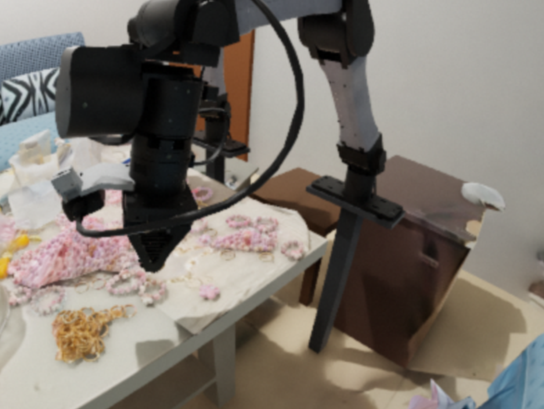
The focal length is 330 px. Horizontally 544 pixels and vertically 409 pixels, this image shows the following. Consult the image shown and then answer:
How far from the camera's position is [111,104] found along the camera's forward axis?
0.695 feet

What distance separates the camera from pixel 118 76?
0.21 m

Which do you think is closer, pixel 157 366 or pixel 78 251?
pixel 157 366

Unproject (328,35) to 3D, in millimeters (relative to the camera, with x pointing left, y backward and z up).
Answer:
(-76, -397, 226)

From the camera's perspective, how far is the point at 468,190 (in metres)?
0.83

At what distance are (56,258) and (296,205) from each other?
28.52 inches

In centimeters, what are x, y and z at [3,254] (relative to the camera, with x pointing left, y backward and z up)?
(44.1, -41.0, -7.7)

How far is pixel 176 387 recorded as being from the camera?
61.1cm

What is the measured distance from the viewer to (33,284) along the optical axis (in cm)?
37.5

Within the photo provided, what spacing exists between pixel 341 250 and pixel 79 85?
0.65m

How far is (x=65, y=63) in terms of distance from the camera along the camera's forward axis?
193 millimetres

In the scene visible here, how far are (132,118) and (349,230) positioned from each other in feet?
1.85

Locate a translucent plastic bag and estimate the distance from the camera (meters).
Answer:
(36, 185), 0.565 meters

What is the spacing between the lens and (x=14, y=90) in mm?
1351

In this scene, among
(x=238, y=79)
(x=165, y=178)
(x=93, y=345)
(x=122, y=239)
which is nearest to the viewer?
(x=165, y=178)

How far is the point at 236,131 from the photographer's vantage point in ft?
6.53

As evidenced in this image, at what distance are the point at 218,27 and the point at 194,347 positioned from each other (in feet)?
1.13

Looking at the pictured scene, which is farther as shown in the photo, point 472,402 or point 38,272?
point 472,402

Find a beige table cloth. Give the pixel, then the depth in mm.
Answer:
(200, 314), 385 mm
